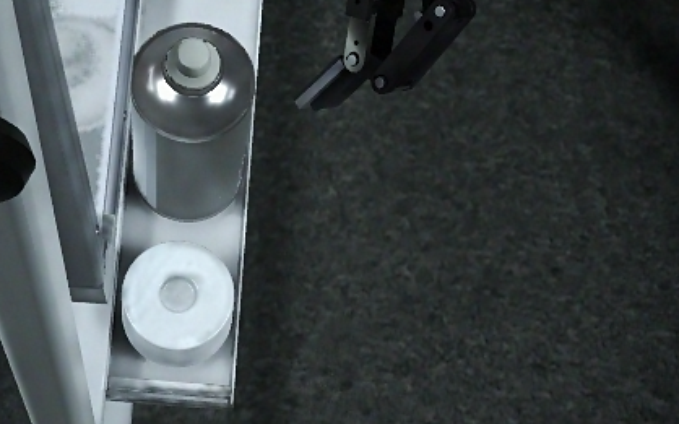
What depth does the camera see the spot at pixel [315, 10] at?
approx. 1.84 metres
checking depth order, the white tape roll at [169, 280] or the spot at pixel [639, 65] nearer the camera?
the white tape roll at [169, 280]
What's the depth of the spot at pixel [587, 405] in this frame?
approx. 1.74 metres
